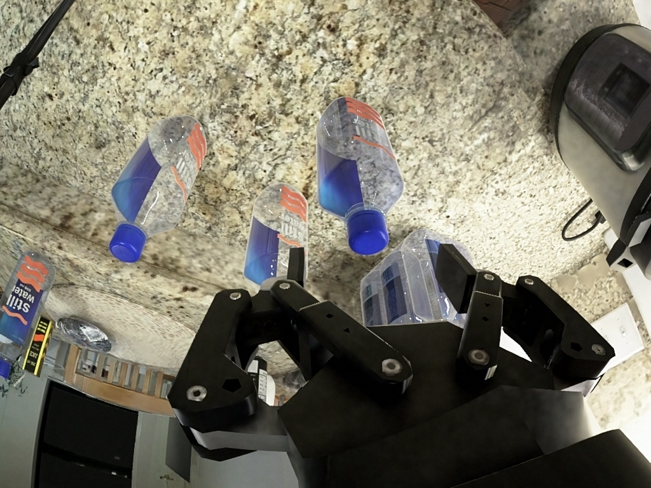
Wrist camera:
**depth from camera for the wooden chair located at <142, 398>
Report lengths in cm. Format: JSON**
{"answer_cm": 85.6}

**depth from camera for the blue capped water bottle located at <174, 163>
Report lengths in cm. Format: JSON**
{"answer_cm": 25.5}

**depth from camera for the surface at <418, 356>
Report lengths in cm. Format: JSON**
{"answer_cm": 8.4}

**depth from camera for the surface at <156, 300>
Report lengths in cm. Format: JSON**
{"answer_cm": 39.9}

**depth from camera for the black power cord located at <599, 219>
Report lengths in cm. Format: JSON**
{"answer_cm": 43.2}

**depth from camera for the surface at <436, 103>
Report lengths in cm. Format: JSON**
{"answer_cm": 31.1}

